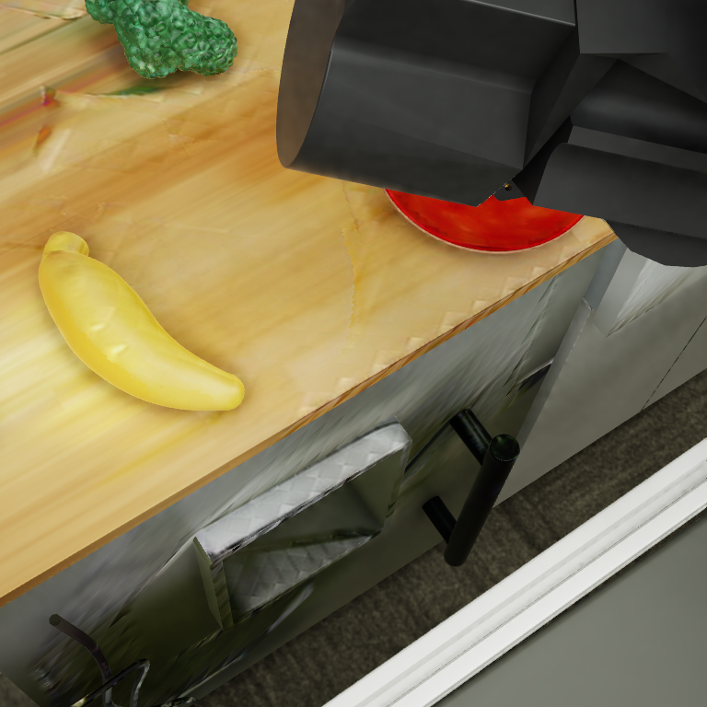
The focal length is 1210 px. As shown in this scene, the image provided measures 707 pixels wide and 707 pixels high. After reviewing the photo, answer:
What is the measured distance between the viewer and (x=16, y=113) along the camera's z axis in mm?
507

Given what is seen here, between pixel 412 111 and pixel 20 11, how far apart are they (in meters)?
0.335

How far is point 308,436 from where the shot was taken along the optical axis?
21.74 inches

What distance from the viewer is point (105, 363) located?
434 millimetres

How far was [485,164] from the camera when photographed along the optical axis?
0.262 metres

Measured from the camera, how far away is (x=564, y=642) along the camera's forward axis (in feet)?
1.458

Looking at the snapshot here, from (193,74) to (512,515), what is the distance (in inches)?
23.90

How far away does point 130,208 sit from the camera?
49.0cm

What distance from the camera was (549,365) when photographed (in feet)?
2.326

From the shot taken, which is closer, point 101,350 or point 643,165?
point 643,165

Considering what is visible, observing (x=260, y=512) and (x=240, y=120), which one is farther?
(x=260, y=512)

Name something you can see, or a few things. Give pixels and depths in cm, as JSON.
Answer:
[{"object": "green broccoli", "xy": [167, 29], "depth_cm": 48.9}, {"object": "yellow banana", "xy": [144, 348], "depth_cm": 43.3}]

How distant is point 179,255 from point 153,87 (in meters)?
0.083

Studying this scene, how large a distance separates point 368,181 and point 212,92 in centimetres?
26.3

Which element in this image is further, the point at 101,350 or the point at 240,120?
the point at 240,120

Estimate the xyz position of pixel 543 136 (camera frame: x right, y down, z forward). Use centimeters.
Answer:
(4.0, -4.6, 25.6)

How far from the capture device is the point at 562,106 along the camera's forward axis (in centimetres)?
24.8

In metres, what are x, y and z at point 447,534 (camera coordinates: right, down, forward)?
(0.063, 0.121, 0.806)
